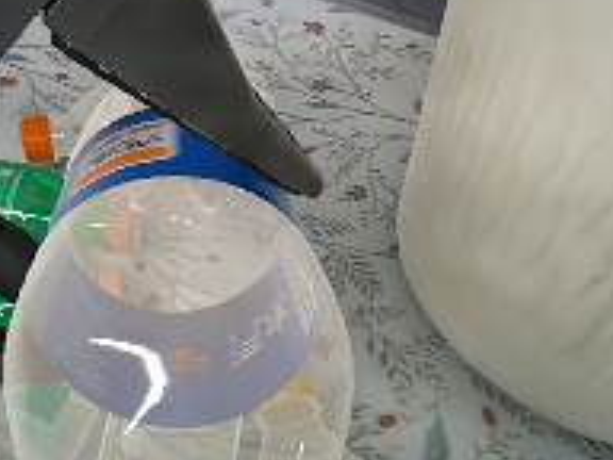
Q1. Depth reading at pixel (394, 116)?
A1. around 49.8 centimetres

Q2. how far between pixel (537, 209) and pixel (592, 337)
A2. around 6.2 centimetres

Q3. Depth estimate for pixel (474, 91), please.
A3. around 28.6 centimetres

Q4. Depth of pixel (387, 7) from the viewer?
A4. around 60.1 centimetres

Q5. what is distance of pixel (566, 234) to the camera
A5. around 27.6 centimetres

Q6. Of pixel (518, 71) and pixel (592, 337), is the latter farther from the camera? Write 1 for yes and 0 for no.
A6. 1

